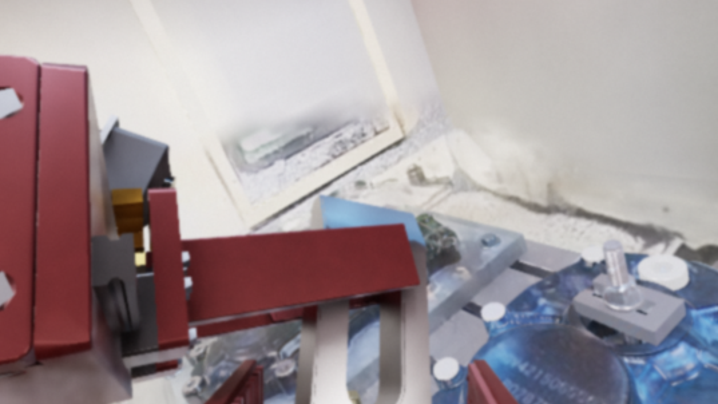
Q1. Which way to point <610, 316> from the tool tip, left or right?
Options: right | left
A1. right

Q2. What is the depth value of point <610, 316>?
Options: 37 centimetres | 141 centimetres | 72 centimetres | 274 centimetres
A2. 37 centimetres

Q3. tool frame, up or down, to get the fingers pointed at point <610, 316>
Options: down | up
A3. down

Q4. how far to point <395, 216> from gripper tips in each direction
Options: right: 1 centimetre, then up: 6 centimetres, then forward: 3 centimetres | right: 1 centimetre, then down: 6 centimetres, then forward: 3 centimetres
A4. right: 1 centimetre, then up: 6 centimetres, then forward: 3 centimetres

